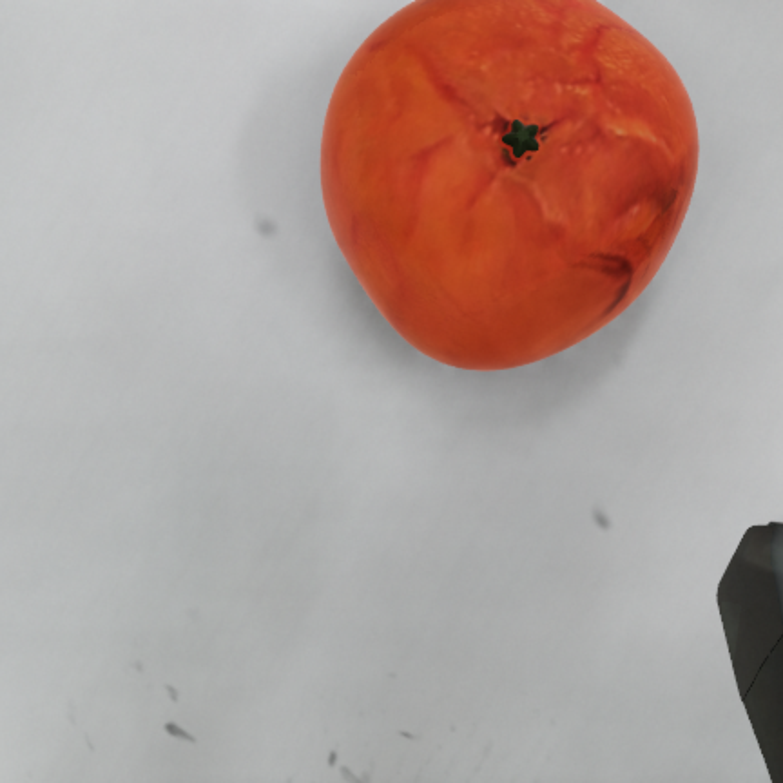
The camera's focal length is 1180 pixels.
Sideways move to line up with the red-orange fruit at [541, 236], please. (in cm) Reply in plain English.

3.2 cm to the right, approximately.

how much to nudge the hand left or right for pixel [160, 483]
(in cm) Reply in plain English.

That's 4.2 cm to the left.

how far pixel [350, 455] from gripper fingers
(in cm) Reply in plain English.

12.3 cm away.

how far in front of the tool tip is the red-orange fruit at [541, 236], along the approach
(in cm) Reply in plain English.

Roughly 6.3 cm.

